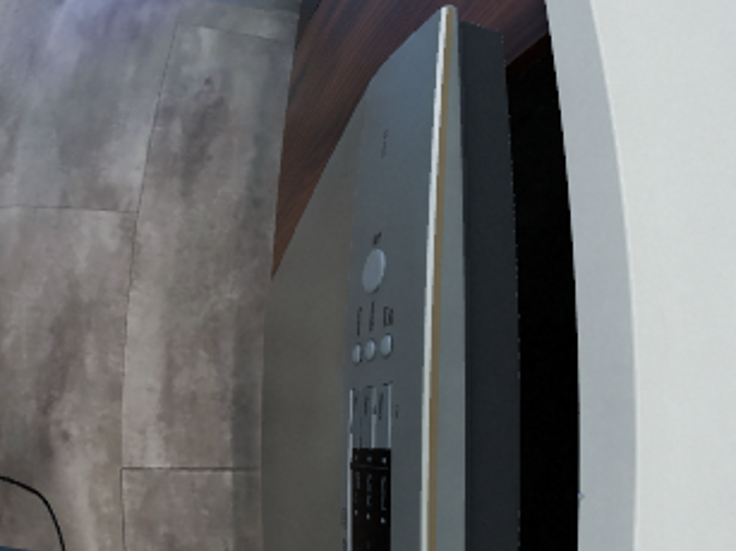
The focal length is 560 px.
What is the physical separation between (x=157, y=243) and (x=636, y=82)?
2.934ft

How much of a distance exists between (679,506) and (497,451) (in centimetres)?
8.9

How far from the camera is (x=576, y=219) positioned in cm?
25.9

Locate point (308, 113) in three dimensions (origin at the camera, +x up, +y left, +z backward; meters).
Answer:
(0.258, 0.096, -0.861)

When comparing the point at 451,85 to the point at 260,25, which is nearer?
the point at 451,85

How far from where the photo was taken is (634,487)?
197 millimetres

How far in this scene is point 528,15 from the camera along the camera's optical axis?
332 millimetres

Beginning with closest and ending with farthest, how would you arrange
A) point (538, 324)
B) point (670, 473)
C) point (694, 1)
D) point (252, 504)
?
1. point (670, 473)
2. point (694, 1)
3. point (252, 504)
4. point (538, 324)

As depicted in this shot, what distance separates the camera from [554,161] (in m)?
0.46

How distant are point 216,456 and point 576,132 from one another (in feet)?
2.79

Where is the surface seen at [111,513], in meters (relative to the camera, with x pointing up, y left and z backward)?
(-0.385, 0.454, -0.828)

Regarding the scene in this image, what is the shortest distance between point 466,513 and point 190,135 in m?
1.01

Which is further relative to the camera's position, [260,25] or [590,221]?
[260,25]

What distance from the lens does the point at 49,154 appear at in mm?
944

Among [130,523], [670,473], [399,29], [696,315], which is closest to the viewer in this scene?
[670,473]

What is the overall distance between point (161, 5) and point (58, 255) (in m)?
0.60

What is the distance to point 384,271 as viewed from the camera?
274 millimetres

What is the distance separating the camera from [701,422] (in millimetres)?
221

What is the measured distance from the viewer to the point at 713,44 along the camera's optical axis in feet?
1.05

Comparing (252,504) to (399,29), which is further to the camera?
(252,504)

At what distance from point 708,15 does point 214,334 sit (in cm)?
88.7

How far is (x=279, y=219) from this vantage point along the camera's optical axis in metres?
0.95

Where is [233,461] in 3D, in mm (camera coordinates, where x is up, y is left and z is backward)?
(-322, 245, -935)
